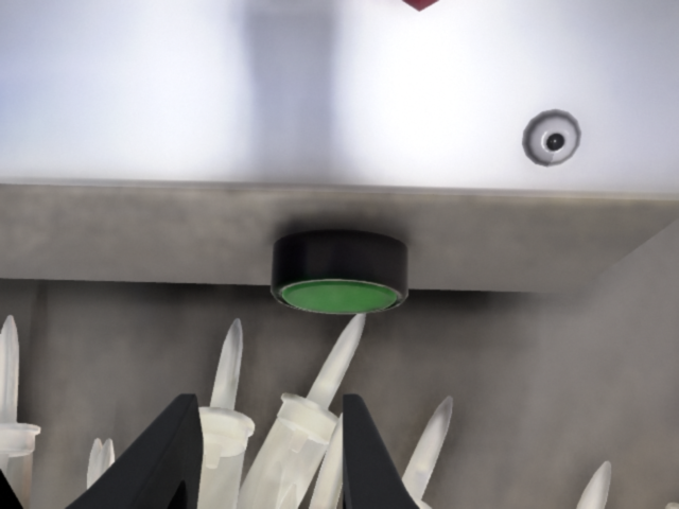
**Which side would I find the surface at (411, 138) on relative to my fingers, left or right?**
right

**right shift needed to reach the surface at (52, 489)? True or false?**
False.

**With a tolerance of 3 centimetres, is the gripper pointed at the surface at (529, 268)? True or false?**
False.

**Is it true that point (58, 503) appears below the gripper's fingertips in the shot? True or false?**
True.

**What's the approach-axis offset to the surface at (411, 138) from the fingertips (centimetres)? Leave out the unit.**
1.7

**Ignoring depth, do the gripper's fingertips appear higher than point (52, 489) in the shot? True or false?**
True.

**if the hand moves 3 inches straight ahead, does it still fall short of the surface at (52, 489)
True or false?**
False.

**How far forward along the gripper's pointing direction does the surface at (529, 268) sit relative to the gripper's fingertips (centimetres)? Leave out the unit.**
4.3

